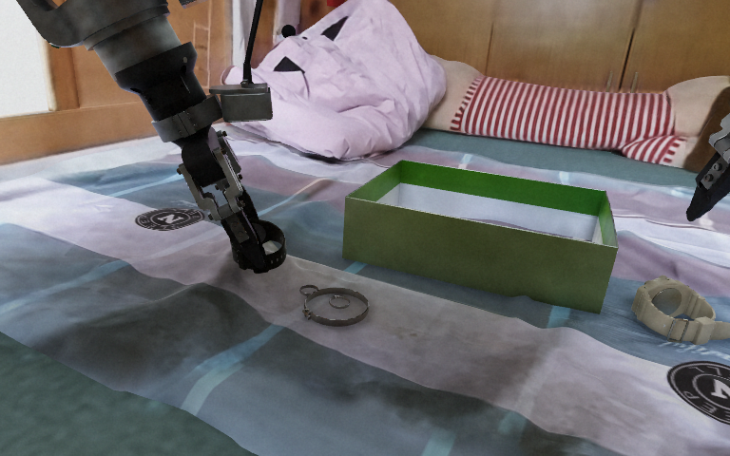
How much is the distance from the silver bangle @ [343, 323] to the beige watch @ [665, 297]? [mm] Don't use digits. Three hundred one millimetres
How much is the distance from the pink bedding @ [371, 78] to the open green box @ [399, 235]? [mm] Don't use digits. Six hundred thirty-nine millimetres
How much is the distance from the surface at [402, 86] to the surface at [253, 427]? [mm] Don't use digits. Nine hundred forty-one millimetres
